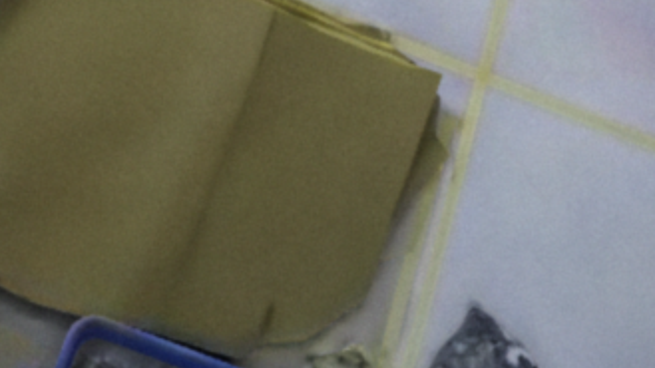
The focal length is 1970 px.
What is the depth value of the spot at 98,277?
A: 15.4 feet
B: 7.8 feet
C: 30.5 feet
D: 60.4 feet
B
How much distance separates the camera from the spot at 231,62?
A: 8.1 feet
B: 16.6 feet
A
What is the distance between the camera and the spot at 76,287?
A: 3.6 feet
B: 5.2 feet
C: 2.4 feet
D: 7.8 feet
D
